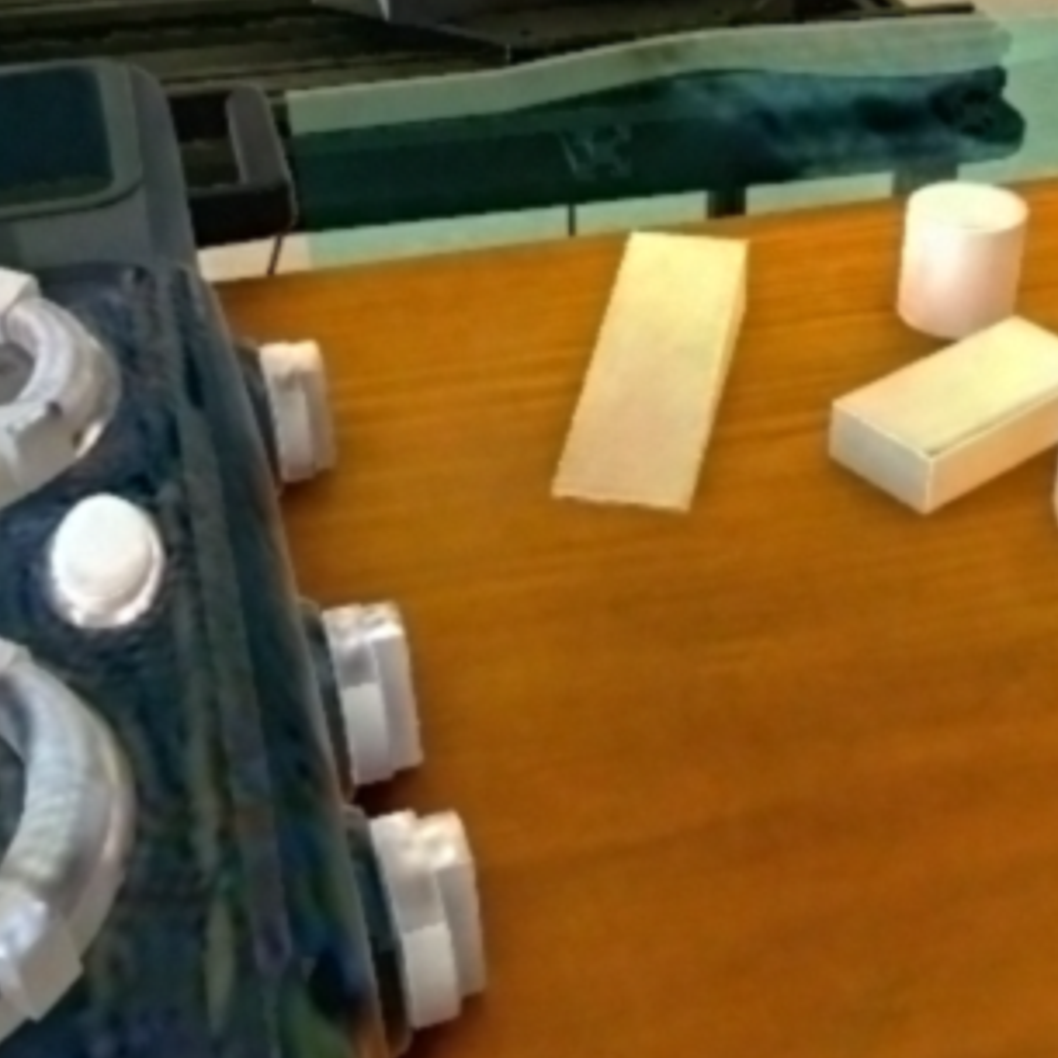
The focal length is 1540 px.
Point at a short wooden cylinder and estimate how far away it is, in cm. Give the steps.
Pixel: (938, 286)
Edges: (950, 336), (972, 180)
Size in pixels = √((972 − 950)² + (336 − 180)²) = 158 px
True size ≈ 4.0 cm
Depth = focal length × true size ÷ size in pixels = 1540 × 4.0 ÷ 158 = 39.0 cm
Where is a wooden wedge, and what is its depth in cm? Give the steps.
Pixel: (685, 338)
Edges: (593, 353), (721, 389)
Size in pixels = √((721 − 593)² + (389 − 353)²) = 133 px
True size ≈ 3.2 cm
Depth = focal length × true size ÷ size in pixels = 1540 × 3.2 ÷ 133 = 37.1 cm
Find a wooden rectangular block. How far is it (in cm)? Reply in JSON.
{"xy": [931, 417], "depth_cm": 32.9}
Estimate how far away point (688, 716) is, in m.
0.277
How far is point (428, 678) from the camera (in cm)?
28.7
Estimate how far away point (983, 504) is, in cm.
32.8
